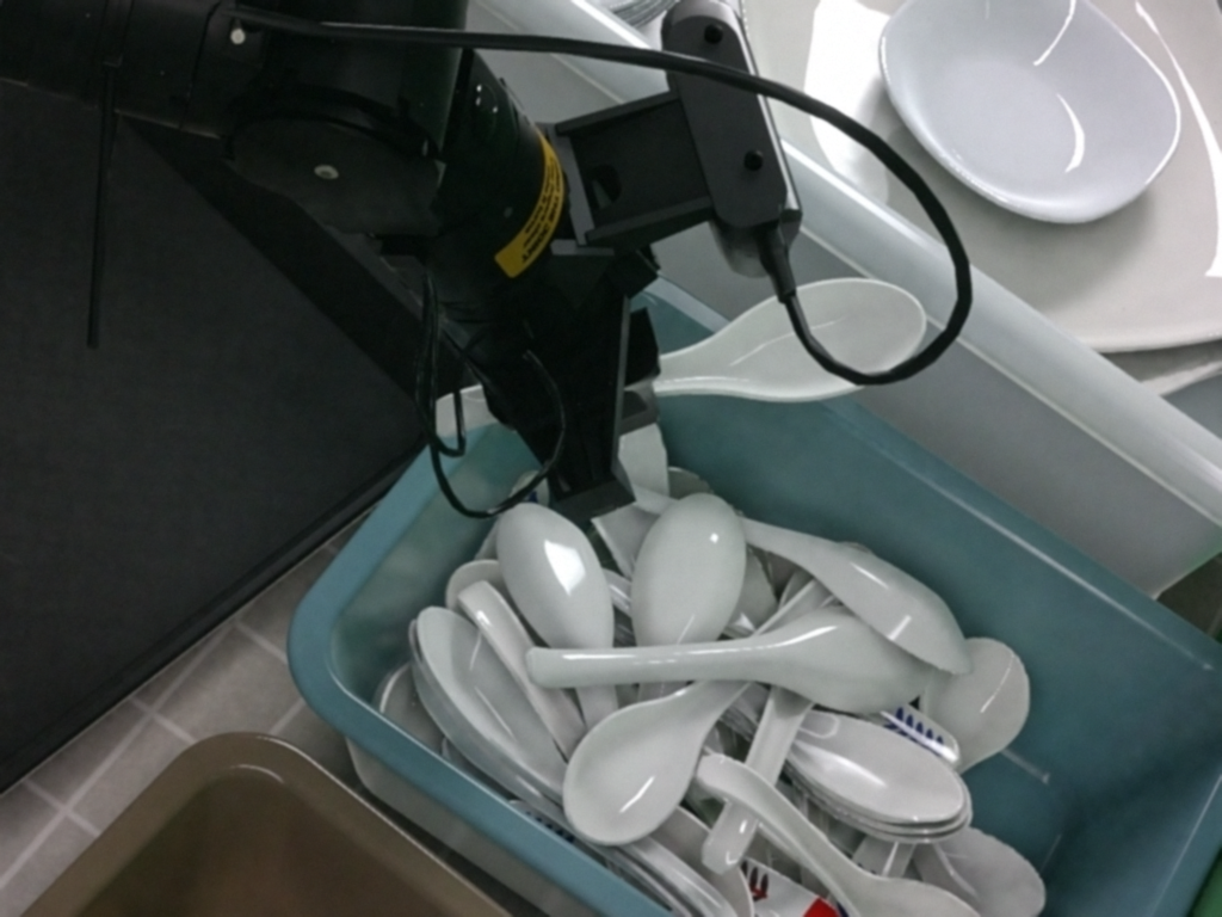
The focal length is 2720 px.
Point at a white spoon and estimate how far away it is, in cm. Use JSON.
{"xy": [648, 776], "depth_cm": 93.7}
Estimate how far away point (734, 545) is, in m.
0.98
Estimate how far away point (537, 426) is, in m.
0.80
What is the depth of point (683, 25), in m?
0.79
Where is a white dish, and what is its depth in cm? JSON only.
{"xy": [1028, 79], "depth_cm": 117.2}
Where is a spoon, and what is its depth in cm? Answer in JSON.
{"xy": [869, 580], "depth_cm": 97.4}
